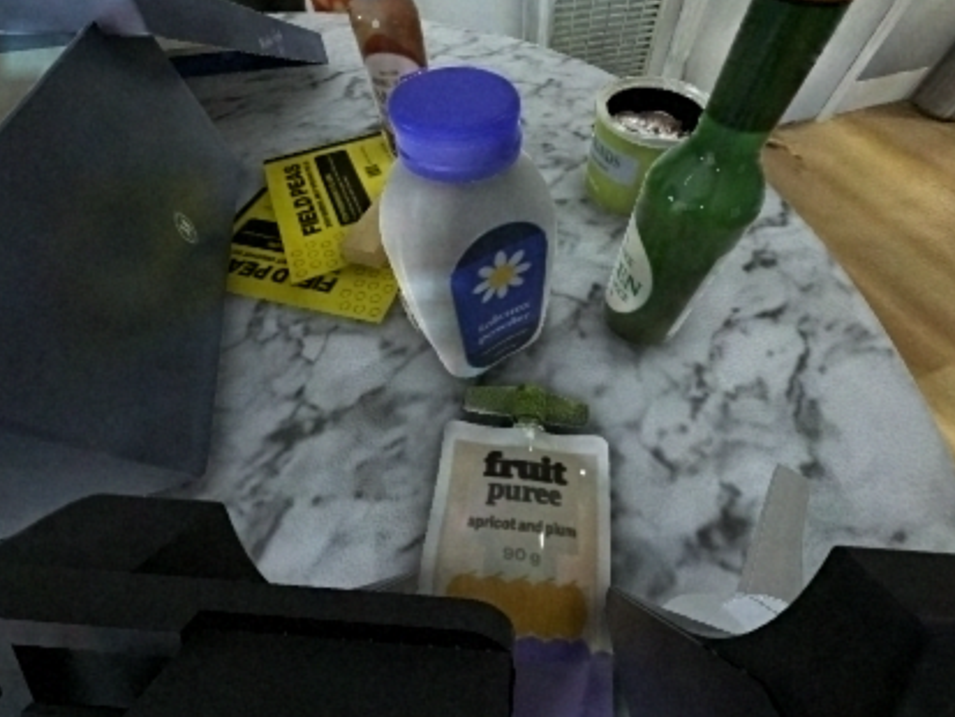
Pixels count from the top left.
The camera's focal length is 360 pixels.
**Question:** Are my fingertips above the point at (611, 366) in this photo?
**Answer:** No.

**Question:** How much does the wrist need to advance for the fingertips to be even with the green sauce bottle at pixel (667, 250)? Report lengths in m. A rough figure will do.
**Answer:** 0.05 metres more.

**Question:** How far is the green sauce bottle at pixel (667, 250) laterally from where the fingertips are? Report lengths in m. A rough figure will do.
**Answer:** Roughly 0.07 metres to the right.

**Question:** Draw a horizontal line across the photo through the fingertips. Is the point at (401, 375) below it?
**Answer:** No.

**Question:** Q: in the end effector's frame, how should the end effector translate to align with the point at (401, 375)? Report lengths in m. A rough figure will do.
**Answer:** Jog 0.07 metres to the left and 0.05 metres up.

